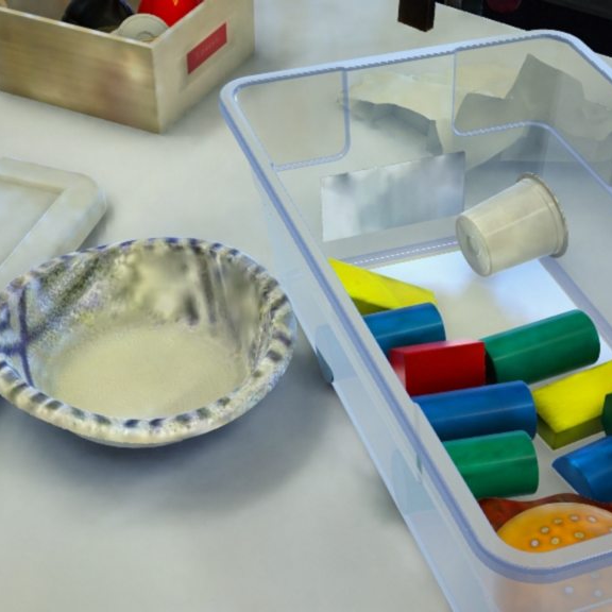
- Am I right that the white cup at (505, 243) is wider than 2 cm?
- Yes
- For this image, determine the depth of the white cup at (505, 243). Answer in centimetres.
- 64.7 cm
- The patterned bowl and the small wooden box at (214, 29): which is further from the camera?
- The small wooden box
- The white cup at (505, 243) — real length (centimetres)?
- 6.0 cm
